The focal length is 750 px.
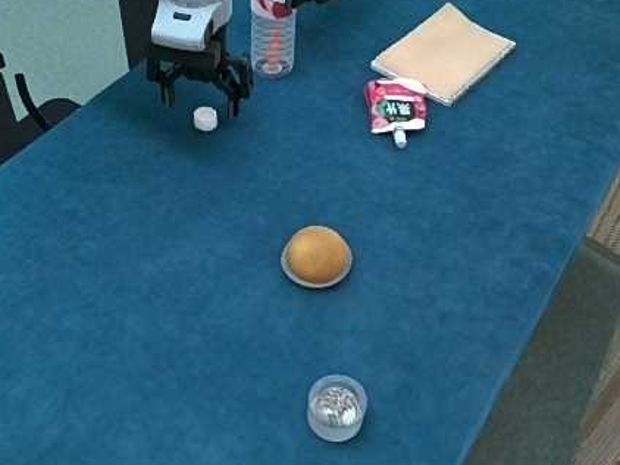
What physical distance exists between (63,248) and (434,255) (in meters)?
0.465

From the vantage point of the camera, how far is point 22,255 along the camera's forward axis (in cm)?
92.0

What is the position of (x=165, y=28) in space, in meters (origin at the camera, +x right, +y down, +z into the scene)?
(-0.172, -0.243, 0.892)

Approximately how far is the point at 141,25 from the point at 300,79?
468 mm

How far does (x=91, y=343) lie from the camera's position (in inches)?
33.22

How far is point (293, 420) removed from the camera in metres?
0.797

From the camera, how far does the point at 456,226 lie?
3.260 ft

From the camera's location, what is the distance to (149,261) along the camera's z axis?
92.6 cm

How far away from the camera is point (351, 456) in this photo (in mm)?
774

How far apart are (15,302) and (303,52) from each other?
61.6 centimetres

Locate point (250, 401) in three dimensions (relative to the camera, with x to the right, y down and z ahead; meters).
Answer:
(-0.064, 0.182, 0.809)

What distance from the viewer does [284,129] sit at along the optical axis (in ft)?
3.611

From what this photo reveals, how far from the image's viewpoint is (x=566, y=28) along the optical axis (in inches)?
51.71

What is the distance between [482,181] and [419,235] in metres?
0.144

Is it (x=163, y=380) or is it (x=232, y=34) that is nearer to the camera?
(x=163, y=380)

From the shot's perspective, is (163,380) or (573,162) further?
(573,162)

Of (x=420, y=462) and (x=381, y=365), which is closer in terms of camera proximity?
(x=420, y=462)
